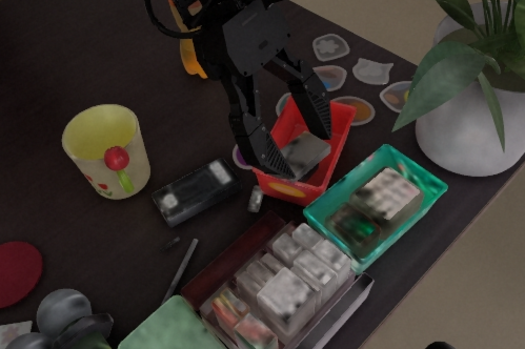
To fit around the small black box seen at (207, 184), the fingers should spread 53 mm.
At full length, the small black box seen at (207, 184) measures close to 108 mm.
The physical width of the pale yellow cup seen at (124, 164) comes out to 123 mm.
